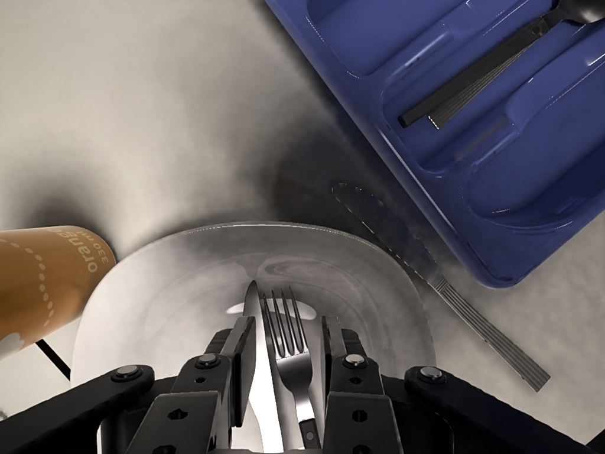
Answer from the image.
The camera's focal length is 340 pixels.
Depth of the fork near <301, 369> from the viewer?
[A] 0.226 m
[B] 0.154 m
A
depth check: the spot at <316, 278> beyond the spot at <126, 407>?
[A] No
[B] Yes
B
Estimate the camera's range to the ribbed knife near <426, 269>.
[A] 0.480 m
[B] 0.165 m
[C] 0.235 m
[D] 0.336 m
C
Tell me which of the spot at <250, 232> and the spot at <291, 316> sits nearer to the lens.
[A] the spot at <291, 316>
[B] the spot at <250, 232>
B
